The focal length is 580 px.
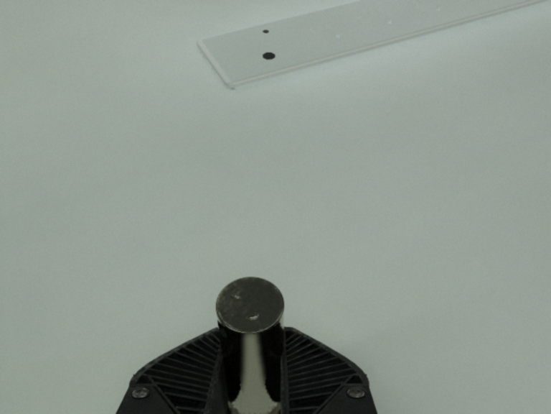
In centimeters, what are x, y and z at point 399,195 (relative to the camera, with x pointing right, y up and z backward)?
(6.4, 0.6, -29.6)

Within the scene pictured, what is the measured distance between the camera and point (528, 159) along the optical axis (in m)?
0.315

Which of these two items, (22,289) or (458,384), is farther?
(22,289)

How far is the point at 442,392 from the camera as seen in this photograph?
0.734 feet

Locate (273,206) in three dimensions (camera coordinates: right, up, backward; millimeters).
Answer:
(-1, 0, -291)

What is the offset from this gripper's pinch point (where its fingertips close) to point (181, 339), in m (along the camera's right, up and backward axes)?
(-0.032, -0.001, -0.036)

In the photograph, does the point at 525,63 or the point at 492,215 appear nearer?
the point at 492,215

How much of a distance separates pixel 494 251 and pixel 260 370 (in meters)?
0.148

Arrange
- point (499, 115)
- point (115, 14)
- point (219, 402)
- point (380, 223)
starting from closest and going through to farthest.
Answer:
point (219, 402)
point (380, 223)
point (499, 115)
point (115, 14)

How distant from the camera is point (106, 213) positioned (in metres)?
0.287

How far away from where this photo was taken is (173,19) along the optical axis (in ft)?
1.369

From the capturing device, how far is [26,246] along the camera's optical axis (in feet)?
0.894

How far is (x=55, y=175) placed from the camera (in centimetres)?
30.6

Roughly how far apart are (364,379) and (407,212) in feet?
0.455

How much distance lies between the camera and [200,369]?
170 millimetres

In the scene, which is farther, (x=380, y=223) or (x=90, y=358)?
(x=380, y=223)

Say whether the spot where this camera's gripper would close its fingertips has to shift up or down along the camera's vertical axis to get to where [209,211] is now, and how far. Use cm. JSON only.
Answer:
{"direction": "up", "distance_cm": 5.1}

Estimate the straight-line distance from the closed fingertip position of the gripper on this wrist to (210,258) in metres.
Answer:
0.075

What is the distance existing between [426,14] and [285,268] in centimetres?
24.7

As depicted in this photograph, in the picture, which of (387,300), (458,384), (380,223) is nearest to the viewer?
(458,384)

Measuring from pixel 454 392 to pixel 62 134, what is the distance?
245 mm

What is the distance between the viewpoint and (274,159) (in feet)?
1.033

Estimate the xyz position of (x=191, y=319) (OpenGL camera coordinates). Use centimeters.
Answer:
(-3.6, -4.8, -24.6)

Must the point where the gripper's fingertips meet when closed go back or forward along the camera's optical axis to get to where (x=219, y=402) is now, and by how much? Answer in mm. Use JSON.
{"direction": "back", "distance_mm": 35}

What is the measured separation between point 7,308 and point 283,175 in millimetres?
146

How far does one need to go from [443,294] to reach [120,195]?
164 mm

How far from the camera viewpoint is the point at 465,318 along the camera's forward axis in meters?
0.246
